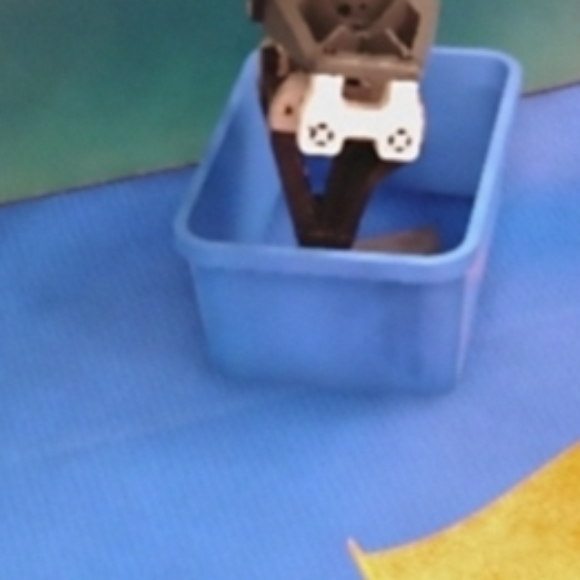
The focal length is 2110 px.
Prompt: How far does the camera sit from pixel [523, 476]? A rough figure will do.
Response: Somewhere near 33 in.

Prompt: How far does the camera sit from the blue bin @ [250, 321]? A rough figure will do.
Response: Somewhere near 35 in.

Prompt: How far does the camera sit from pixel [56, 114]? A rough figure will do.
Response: Somewhere near 40 in.

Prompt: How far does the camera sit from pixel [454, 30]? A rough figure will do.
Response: Somewhere near 42 in.

